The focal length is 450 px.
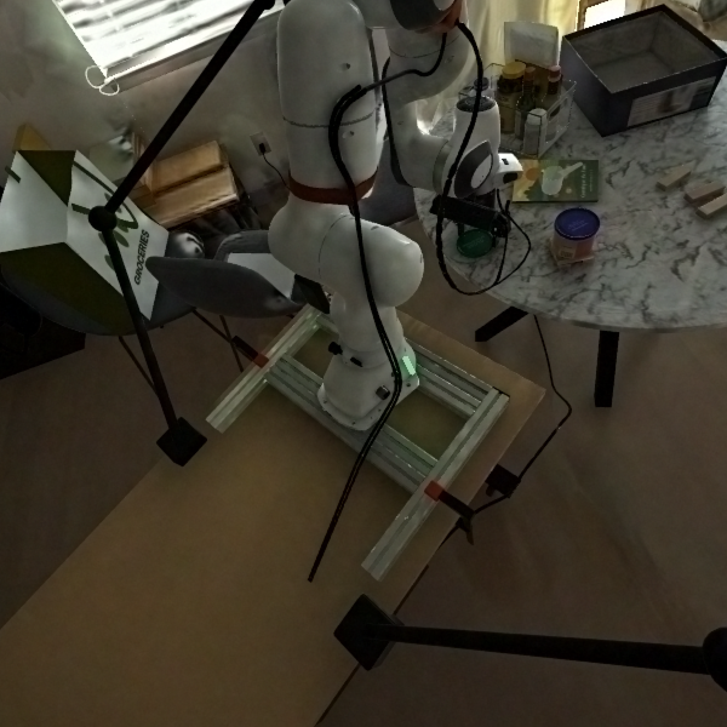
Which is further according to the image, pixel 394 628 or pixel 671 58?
pixel 671 58

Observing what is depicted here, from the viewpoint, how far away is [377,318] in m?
0.61

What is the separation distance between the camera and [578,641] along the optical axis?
49.1 centimetres

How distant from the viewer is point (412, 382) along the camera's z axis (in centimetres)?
89.6

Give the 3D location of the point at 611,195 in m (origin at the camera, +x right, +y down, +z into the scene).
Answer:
(0.586, -0.397, 1.054)

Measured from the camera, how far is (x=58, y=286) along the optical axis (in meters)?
1.34

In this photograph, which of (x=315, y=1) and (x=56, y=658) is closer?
(x=315, y=1)

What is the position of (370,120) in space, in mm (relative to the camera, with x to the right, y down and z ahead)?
(7, -278, 508)

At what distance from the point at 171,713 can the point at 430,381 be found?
745 mm

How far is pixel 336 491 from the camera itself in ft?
2.92

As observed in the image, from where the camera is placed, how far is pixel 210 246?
2.33 meters

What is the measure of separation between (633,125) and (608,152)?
0.330ft

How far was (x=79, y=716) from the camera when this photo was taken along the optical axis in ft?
2.63

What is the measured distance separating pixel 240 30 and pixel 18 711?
1.32 m

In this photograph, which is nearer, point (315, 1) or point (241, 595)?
point (315, 1)

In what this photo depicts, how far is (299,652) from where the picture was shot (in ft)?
2.53

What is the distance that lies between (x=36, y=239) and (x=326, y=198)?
1307 mm

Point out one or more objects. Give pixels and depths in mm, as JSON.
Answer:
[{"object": "green lid", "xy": [478, 248], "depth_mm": 1061}, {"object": "chair", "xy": [204, 287], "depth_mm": 1293}, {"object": "blue lid", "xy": [567, 223], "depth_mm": 927}, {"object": "wooden furniture", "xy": [212, 177], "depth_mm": 1999}, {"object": "storage box", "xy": [617, 56], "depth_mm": 1272}]
